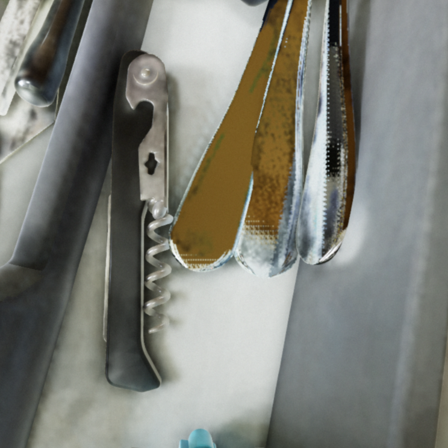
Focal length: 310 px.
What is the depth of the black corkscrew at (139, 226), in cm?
11.3
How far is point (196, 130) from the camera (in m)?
0.127
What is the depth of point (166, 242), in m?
0.113
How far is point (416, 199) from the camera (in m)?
0.077
